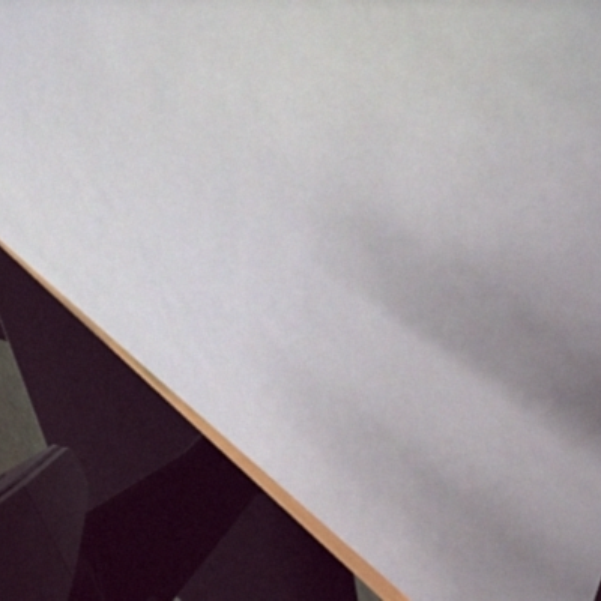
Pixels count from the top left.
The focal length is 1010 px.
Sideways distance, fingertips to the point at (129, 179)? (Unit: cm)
5.1 cm to the left.
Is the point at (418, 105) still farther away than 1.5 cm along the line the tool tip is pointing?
Yes.
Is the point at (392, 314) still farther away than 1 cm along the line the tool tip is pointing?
Yes.
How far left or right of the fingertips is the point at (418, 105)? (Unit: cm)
0.6 cm to the right.
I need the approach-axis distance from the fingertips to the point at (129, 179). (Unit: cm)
7.6 cm.
